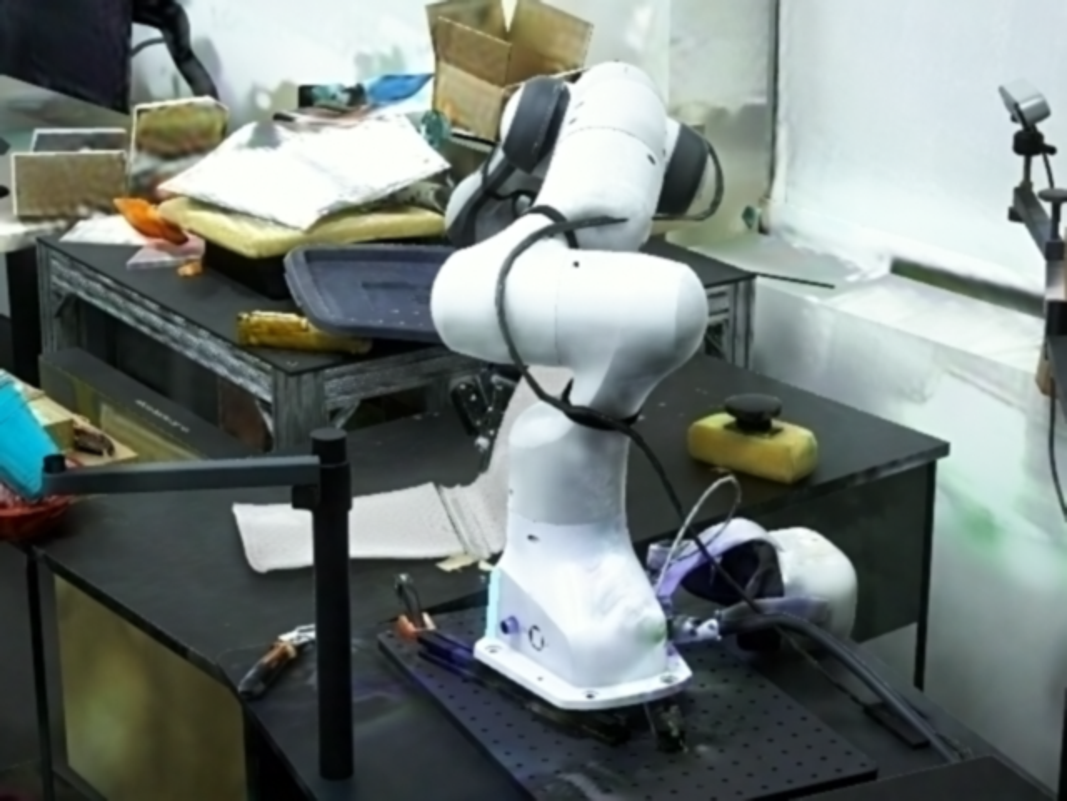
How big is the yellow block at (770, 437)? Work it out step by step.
Real size ~ 14.9 cm
Edge pixels: (701, 419), (816, 450)
Size in the image = sqrt((816 - 701)**2 + (450 - 419)**2) = 119 px
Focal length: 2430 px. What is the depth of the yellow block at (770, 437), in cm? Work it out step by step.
Distance from the camera = focal length * real size / size in the image = 2430 * 14.9 / 119 = 304.3 cm
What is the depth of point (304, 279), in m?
3.17
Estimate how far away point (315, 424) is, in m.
3.11
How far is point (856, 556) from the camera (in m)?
2.98
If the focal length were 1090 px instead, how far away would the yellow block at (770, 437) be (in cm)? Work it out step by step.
Distance from the camera = focal length * real size / size in the image = 1090 * 14.9 / 119 = 136.5 cm
